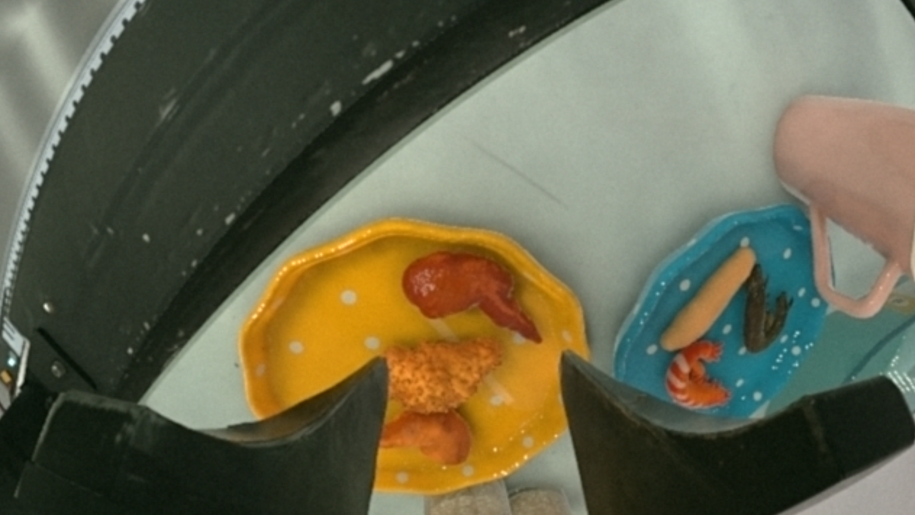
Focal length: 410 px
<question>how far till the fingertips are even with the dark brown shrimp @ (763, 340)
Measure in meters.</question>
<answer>0.054 meters</answer>
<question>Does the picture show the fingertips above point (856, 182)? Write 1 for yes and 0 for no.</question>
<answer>0</answer>
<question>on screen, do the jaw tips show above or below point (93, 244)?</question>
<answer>Below</answer>
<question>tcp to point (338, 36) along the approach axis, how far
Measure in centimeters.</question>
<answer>9.4 centimeters</answer>
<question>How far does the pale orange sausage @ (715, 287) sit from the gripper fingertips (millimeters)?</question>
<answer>162 millimeters</answer>
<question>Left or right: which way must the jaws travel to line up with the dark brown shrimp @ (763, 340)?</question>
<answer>Right</answer>
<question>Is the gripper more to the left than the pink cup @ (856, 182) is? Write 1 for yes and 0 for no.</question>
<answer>1</answer>
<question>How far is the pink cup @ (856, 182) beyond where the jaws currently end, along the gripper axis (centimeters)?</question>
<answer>4.0 centimeters</answer>
